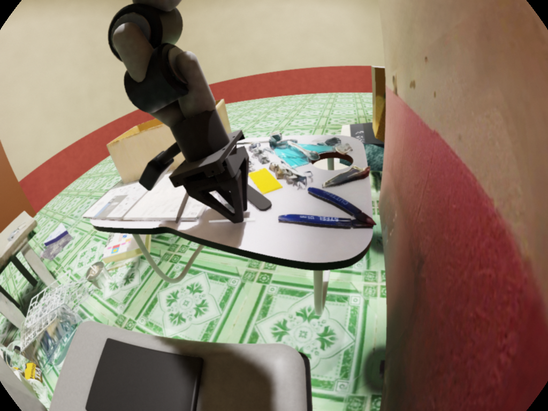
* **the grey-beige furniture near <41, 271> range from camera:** 513 mm
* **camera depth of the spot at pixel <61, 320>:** 404 mm
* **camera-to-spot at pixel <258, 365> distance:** 241 mm
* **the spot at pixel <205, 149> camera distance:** 221 mm
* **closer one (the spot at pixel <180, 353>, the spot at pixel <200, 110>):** The spot at pixel <200, 110>
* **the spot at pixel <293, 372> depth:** 235 mm
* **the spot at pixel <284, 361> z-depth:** 244 mm
